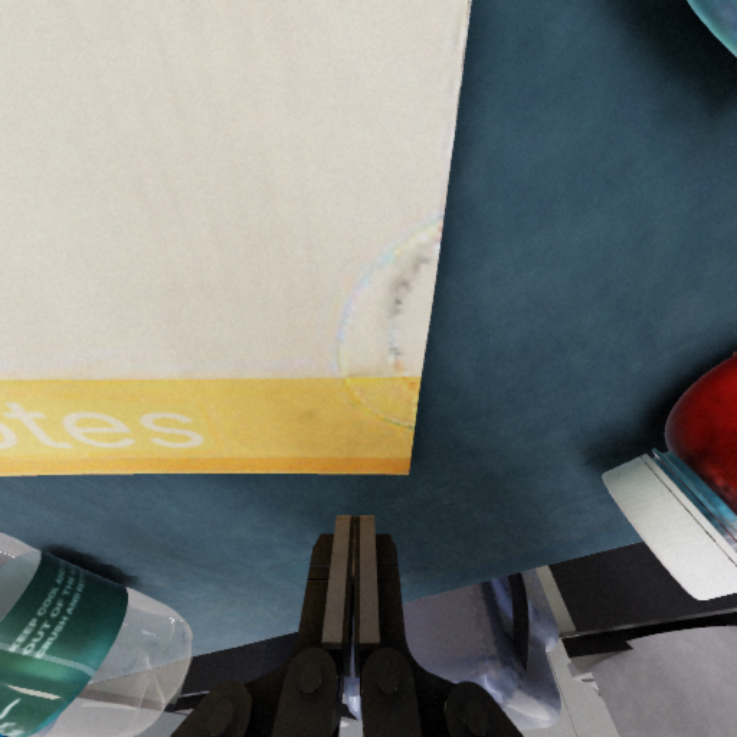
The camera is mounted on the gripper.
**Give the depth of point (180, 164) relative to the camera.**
about 0.063 metres

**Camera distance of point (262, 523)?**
about 0.158 metres

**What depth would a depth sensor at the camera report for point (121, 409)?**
about 0.102 metres

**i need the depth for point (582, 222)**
about 0.077 metres

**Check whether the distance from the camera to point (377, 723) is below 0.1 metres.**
yes

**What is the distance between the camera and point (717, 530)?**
about 0.086 metres

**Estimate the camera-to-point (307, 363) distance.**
about 0.091 metres

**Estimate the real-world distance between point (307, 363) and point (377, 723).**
about 0.083 metres

